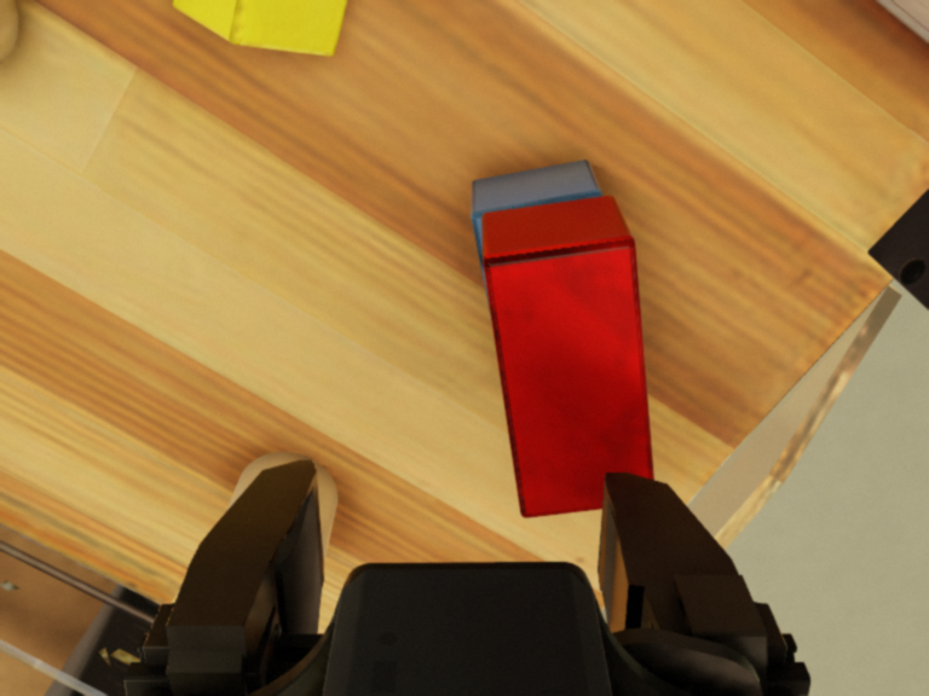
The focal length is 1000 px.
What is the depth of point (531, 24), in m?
0.23
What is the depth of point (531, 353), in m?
0.20
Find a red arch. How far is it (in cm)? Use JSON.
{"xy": [577, 277], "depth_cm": 19.1}
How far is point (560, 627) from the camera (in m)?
0.11
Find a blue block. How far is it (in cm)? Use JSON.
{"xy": [563, 187], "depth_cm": 22.1}
